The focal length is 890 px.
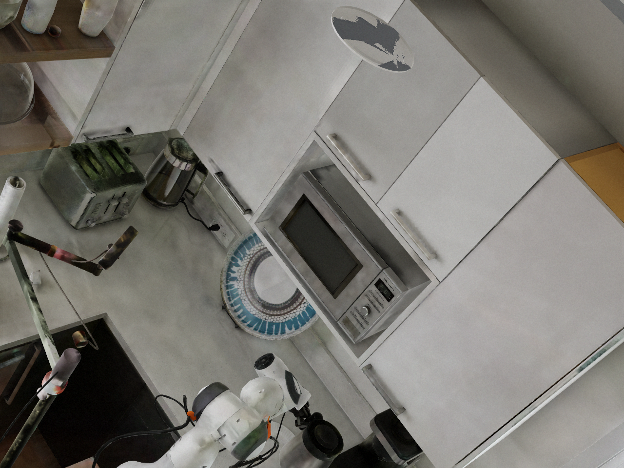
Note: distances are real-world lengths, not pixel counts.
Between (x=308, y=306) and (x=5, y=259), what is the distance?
103.6cm

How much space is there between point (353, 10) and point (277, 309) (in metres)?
1.75

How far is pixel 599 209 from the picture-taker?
2.11 meters

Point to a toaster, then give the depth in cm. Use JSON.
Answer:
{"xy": [83, 199], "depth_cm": 305.9}

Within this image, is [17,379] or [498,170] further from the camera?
[17,379]

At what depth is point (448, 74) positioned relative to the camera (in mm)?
2290

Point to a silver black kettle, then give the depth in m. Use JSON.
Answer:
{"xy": [182, 168], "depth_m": 3.330}

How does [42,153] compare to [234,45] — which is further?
[42,153]

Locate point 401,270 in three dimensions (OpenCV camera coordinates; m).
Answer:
(0.261, 0.106, 2.606)

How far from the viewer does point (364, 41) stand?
154.6 cm

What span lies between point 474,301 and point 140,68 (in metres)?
1.17

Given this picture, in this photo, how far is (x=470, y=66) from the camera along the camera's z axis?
224.5 centimetres

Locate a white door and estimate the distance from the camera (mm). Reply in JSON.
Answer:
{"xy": [148, 54], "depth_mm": 2575}

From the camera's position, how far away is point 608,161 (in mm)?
2298

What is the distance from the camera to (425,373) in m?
2.53

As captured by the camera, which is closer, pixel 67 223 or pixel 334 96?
pixel 334 96

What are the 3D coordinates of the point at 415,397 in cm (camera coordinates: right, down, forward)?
(29.8, 46.8, 256.7)

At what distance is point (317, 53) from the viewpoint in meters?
2.55

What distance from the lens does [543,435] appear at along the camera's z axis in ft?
9.02

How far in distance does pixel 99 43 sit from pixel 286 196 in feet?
2.35
